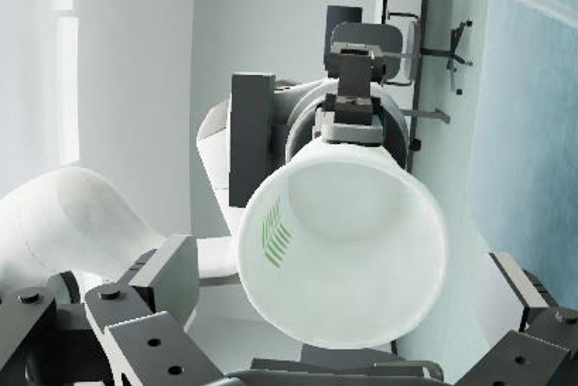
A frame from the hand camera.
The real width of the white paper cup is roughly 7.0 cm.
